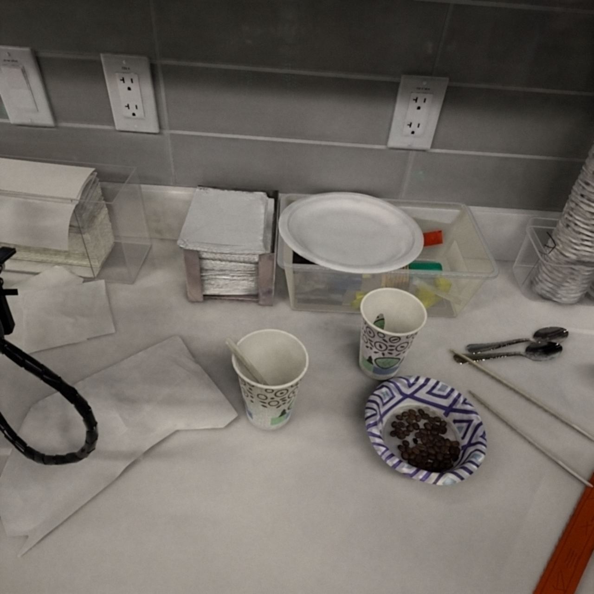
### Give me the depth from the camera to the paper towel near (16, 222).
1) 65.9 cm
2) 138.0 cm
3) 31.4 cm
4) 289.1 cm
1

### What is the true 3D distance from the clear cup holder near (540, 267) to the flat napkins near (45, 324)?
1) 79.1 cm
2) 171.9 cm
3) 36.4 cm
1

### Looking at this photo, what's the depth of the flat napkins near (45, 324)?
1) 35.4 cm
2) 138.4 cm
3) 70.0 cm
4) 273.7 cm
3

